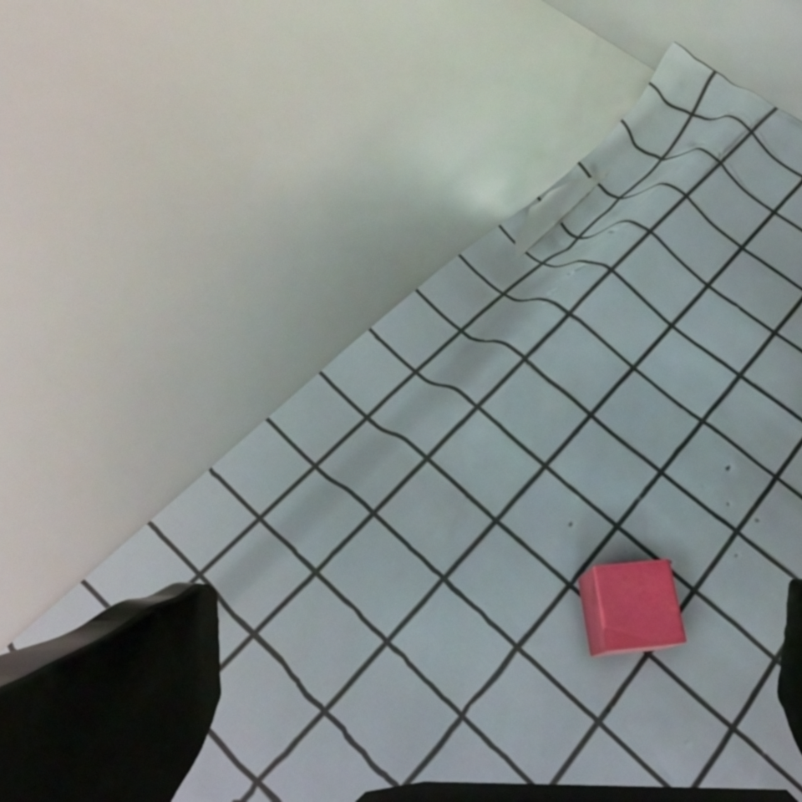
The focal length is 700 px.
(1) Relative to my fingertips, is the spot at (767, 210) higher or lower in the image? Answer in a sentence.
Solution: In the image, the spot at (767, 210) appears higher than the fingertips.
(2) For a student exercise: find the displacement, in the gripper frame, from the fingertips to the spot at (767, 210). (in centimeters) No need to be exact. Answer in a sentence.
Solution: The end effector reaches the spot at (767, 210) with its fingertips after moving 19 cm to the right, 11 cm up and 36 cm forward.
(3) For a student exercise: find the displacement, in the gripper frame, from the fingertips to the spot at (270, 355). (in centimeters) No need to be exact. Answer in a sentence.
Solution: The end effector reaches the spot at (270, 355) with its fingertips after moving 12 cm to the left, 2 cm up and 30 cm forward.
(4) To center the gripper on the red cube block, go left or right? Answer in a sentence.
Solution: The red cube block is positioned to the gripper's right.
